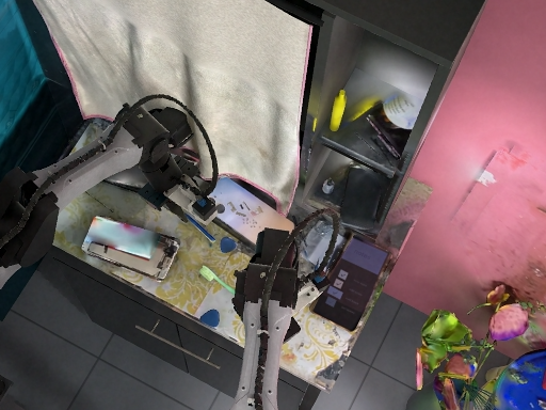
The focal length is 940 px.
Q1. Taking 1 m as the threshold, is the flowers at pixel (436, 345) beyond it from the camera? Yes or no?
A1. yes

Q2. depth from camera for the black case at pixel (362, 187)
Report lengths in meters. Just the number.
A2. 1.68

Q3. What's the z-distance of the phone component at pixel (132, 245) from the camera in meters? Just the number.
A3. 1.66

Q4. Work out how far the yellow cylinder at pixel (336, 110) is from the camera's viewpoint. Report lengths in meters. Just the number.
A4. 1.37

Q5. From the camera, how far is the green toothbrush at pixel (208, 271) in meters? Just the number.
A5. 1.65

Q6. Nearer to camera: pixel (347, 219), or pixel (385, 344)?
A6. pixel (347, 219)

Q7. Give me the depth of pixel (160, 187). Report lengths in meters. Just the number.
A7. 1.59

